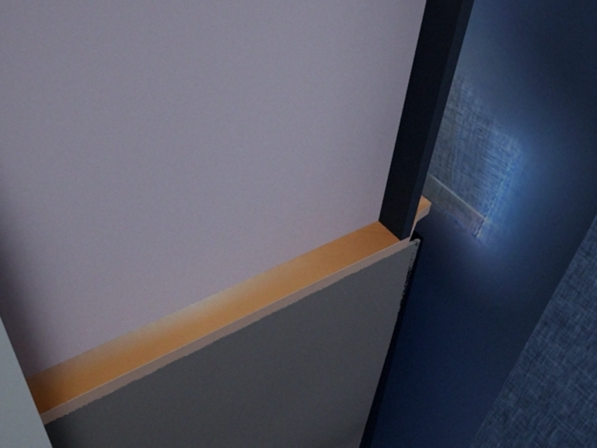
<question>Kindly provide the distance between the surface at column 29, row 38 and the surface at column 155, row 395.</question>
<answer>26.0cm.</answer>
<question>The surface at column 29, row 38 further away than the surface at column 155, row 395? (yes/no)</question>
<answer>No.</answer>
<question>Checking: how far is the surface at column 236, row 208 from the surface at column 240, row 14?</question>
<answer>13.4cm.</answer>
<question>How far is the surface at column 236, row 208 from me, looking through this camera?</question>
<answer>40.4cm.</answer>
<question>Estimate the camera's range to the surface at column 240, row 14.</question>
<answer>31.4cm.</answer>
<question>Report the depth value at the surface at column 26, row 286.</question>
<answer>34.0cm.</answer>
